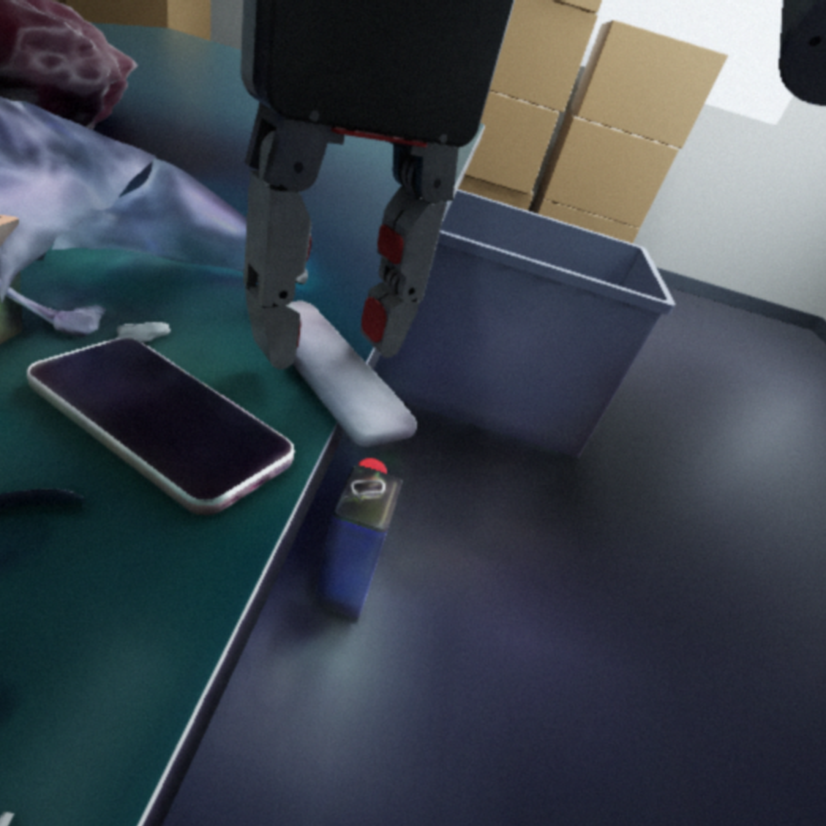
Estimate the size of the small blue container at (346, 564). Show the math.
True size: about 33.8 cm
Edges: (331, 611), (378, 461)
Size in the image = sqrt((378 - 331)^2 + (611 - 461)^2) = 157 px
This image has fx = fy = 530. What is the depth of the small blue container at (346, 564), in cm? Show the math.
Depth = focal length * true size / size in the image = 530 * 33.8 / 157 = 114.1 cm
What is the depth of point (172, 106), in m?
1.010
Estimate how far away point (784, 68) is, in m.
0.250
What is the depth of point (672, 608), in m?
1.404
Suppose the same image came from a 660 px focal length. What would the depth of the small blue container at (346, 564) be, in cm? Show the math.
Depth = focal length * true size / size in the image = 660 * 33.8 / 157 = 142.1 cm
